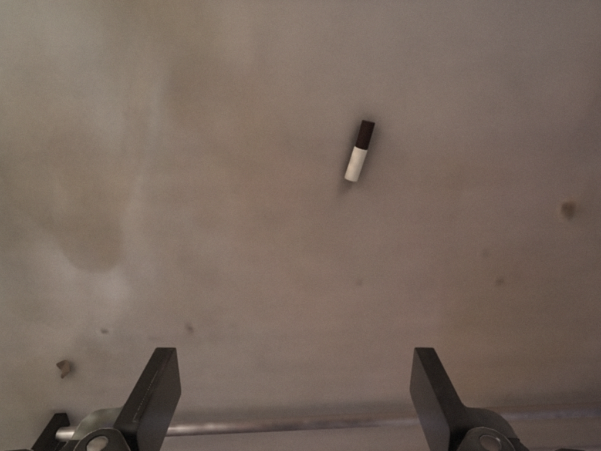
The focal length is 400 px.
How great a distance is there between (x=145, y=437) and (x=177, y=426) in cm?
29.9

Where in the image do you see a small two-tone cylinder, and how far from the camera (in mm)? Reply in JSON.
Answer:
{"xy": [354, 172], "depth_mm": 296}

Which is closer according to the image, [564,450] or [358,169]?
[564,450]

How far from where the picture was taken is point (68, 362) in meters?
0.372

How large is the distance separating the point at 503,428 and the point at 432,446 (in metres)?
0.023

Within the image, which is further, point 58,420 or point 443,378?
point 58,420

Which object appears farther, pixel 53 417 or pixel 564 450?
pixel 53 417

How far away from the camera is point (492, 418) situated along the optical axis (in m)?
0.116

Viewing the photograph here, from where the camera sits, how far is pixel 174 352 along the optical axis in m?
0.141

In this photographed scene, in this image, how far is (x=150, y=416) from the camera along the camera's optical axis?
0.119m

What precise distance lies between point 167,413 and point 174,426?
0.928 feet

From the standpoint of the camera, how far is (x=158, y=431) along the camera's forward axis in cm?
12.5

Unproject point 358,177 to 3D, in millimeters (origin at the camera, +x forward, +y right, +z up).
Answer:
(301, 43, 36)

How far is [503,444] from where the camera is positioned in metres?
0.101

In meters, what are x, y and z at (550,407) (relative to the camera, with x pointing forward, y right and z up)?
(0.375, 0.233, -0.170)

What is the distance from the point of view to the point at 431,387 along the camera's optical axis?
12.5cm

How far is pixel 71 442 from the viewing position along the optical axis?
108mm
